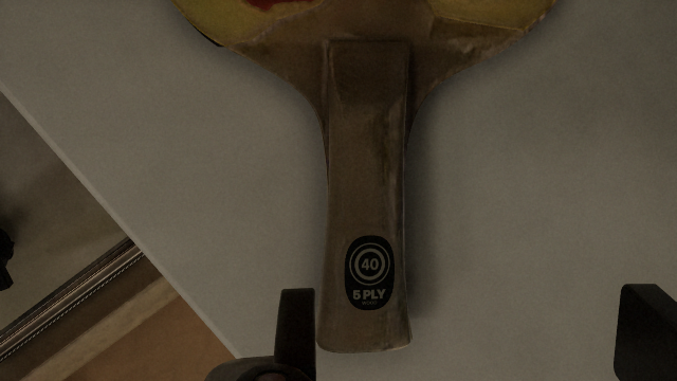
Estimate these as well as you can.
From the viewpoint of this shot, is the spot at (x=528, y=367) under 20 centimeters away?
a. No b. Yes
a. No
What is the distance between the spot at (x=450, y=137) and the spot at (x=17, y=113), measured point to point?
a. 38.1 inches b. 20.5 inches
a. 38.1 inches
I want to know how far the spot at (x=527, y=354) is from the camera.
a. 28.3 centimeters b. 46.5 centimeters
a. 28.3 centimeters
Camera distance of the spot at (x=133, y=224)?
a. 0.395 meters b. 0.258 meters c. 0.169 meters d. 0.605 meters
b. 0.258 meters
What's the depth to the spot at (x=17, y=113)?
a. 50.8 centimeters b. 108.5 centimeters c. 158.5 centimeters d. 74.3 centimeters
b. 108.5 centimeters
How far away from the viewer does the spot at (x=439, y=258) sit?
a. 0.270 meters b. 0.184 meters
a. 0.270 meters
